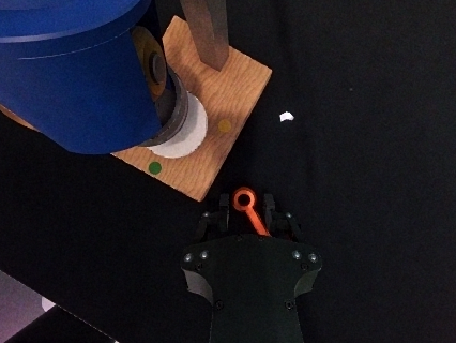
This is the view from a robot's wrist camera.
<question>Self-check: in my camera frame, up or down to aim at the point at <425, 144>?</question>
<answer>up</answer>
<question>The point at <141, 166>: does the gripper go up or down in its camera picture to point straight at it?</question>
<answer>up</answer>
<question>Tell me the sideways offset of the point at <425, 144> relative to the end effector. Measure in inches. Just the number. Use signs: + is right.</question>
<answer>+7.9</answer>
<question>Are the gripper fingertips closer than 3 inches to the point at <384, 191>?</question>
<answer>no</answer>
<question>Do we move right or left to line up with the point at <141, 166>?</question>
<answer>left</answer>
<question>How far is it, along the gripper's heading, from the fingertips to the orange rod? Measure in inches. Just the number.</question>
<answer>0.5</answer>
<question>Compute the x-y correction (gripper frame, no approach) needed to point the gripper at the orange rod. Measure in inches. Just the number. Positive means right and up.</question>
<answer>(+0.0, +0.2)</answer>
